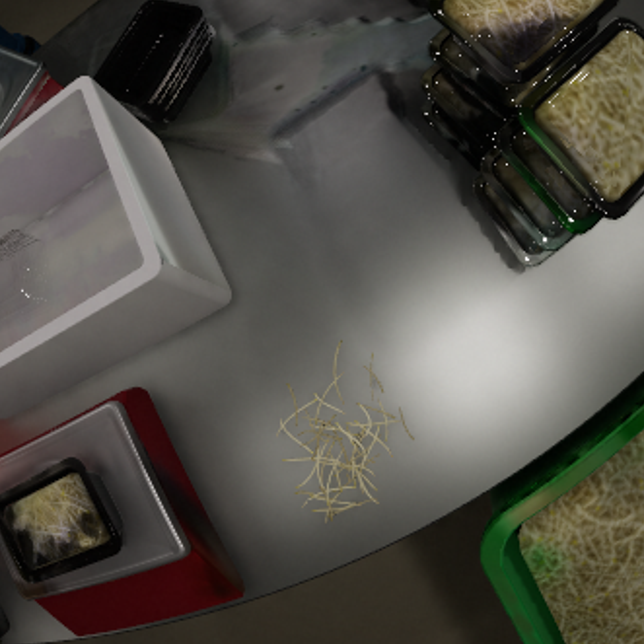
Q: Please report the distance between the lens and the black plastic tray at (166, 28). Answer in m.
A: It's about 0.643m away.
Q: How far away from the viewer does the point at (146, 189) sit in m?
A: Roughly 0.505m from the viewpoint.
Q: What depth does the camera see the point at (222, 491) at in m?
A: Around 0.619m.
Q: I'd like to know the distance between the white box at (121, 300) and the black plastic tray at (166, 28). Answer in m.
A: Best guess: 0.489m.
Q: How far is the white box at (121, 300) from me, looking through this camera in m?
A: Around 0.459m.
